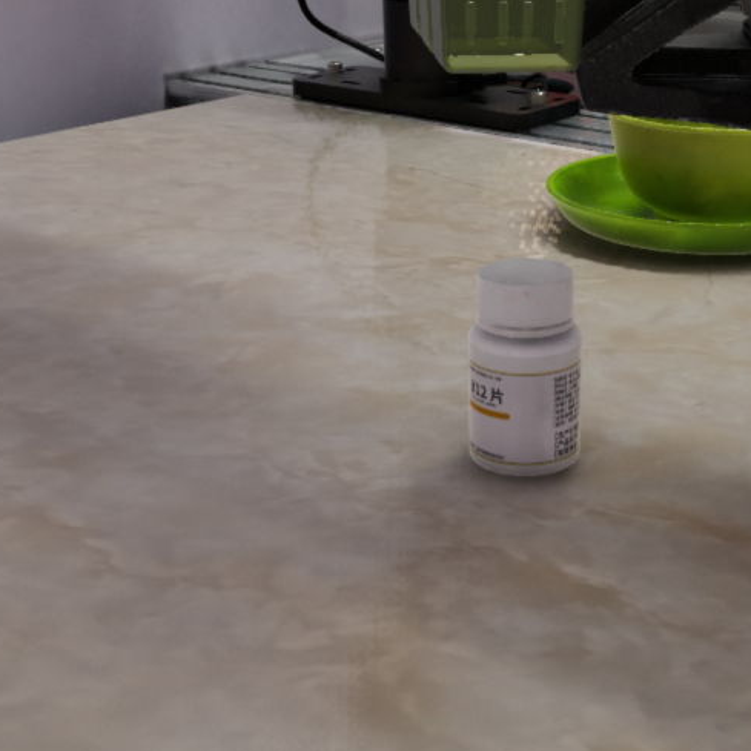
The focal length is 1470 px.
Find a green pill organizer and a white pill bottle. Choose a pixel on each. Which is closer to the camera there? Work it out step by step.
Green pill organizer: at (470, 3), depth ≈ 38.1 cm
White pill bottle: at (509, 416), depth ≈ 43.4 cm
Depths: 38.1 < 43.4
Closer: green pill organizer
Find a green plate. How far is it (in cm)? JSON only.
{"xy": [616, 218], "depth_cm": 64.5}
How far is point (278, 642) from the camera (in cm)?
35.6
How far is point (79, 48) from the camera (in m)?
1.00
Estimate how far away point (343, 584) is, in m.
0.38
